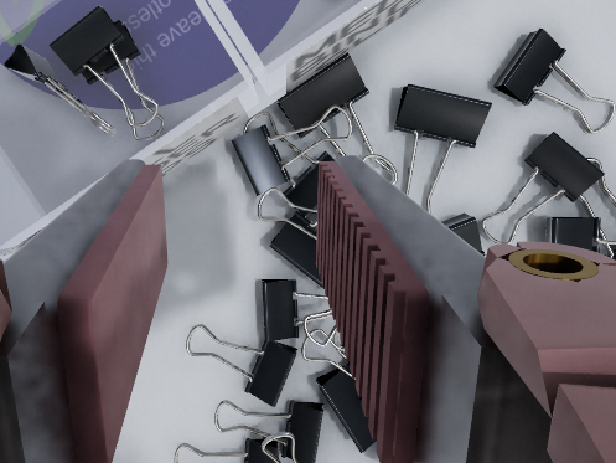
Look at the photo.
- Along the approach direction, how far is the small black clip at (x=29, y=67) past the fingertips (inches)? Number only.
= 3.7
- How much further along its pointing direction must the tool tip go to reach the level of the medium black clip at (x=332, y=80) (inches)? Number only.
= 3.3
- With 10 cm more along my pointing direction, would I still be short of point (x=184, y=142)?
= No
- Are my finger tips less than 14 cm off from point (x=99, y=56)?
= Yes
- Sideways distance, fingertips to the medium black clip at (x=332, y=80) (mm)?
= right: 28
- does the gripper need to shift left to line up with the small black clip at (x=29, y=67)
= Yes
